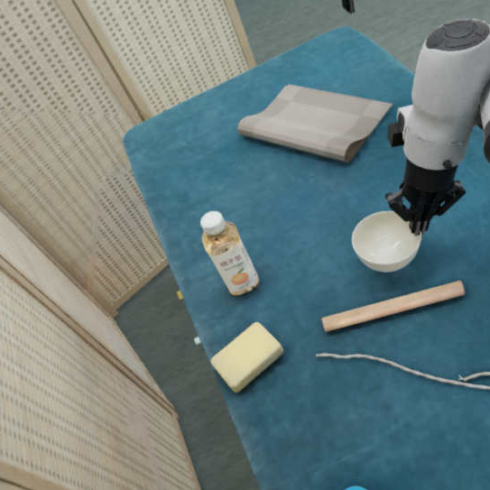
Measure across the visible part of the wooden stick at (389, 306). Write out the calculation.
Actual size ≈ 24.1 cm
Opposite edges: (323, 324), (463, 287)
Size in the image = √((463 − 323)² + (324 − 287)²) = 145 px
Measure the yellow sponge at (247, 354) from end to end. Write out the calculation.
Actual size ≈ 10.7 cm
Opposite edges: (222, 377), (271, 335)
Size in the image = √((271 − 222)² + (377 − 335)²) = 65 px
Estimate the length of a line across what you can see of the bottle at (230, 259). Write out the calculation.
Actual size ≈ 6.1 cm
Opposite edges: (216, 267), (246, 251)
Size in the image = √((246 − 216)² + (267 − 251)²) = 34 px
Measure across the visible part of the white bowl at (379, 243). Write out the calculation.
Actual size ≈ 11.9 cm
Opposite edges: (358, 223), (412, 259)
Size in the image = √((412 − 358)² + (259 − 223)²) = 65 px
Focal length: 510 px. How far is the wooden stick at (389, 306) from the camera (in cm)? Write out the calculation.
Depth = focal length × actual size / size in the image = 510 × 24.1 / 145 = 84.8 cm
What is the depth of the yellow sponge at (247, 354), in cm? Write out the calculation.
Depth = focal length × actual size / size in the image = 510 × 10.7 / 65 = 84.0 cm
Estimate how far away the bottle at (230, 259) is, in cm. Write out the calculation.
Depth = focal length × actual size / size in the image = 510 × 6.1 / 34 = 91.5 cm
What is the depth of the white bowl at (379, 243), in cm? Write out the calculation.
Depth = focal length × actual size / size in the image = 510 × 11.9 / 65 = 93.4 cm
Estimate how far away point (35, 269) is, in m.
1.314
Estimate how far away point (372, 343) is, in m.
0.862
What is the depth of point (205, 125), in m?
1.326
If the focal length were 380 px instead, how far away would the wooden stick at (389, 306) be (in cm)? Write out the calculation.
Depth = focal length × actual size / size in the image = 380 × 24.1 / 145 = 63.2 cm
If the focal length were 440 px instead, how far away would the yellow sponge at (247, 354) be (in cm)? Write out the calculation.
Depth = focal length × actual size / size in the image = 440 × 10.7 / 65 = 72.4 cm
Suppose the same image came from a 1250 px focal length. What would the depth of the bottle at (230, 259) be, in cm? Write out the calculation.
Depth = focal length × actual size / size in the image = 1250 × 6.1 / 34 = 224.3 cm
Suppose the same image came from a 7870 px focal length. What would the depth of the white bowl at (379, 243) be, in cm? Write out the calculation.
Depth = focal length × actual size / size in the image = 7870 × 11.9 / 65 = 1440.8 cm
